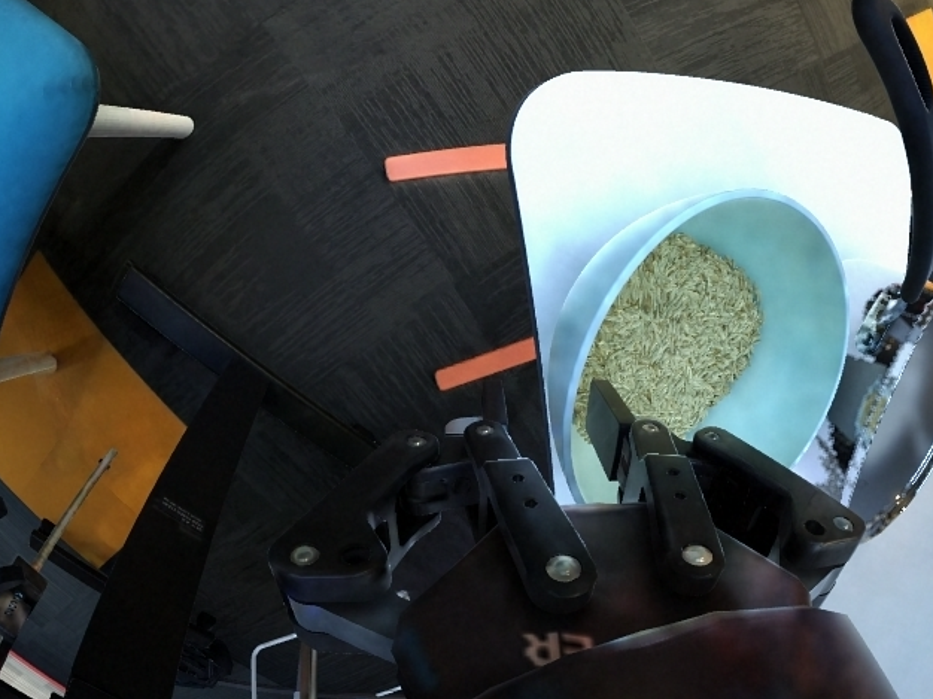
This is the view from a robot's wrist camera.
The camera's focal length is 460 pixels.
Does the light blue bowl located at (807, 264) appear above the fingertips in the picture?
Yes.
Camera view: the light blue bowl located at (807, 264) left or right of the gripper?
right
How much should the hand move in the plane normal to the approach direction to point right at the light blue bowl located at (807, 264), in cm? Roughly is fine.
The gripper should go 12 cm to the right and 6 cm up.
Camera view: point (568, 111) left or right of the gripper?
right
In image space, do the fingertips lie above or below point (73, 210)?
The fingertips appear below point (73, 210) in the shot.
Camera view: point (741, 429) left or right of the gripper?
right
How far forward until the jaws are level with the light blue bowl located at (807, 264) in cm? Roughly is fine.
The light blue bowl located at (807, 264): 1 cm.
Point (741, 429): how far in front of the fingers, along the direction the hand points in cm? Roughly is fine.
3 cm or so.
